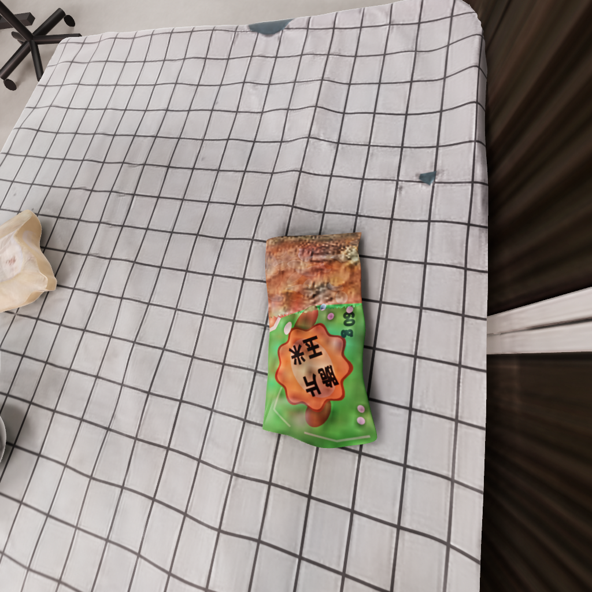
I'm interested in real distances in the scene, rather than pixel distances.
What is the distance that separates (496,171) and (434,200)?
0.092m

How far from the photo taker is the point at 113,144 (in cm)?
38.4

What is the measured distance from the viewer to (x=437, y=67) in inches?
12.35

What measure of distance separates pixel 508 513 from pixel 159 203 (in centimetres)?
53.9

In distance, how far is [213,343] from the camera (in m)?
0.282

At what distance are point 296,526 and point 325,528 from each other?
2.6 centimetres

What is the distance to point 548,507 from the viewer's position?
22.1 cm

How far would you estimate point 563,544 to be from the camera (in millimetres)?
202

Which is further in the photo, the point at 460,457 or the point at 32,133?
the point at 32,133

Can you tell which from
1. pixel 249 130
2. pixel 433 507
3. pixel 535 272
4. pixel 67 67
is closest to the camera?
pixel 433 507

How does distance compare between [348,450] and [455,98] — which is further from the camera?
[455,98]

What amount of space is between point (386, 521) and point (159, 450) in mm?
226

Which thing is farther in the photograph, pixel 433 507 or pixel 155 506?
pixel 155 506

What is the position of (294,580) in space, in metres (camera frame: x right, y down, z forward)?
(-0.001, 0.243, 0.220)

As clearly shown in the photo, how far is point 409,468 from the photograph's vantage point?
0.224m

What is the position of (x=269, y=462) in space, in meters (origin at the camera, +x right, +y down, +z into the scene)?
(-0.026, 0.159, 0.246)

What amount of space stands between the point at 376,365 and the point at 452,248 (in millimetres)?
141

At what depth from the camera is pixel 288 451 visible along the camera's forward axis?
0.245 metres

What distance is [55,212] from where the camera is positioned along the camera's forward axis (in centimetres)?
37.1

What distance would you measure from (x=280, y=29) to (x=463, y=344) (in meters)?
0.486

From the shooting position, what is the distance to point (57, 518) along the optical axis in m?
0.268

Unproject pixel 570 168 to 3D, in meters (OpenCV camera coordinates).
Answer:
(0.219, -0.102, 0.205)

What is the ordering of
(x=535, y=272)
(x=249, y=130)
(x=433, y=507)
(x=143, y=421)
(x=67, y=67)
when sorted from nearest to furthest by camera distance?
(x=433, y=507), (x=535, y=272), (x=143, y=421), (x=249, y=130), (x=67, y=67)
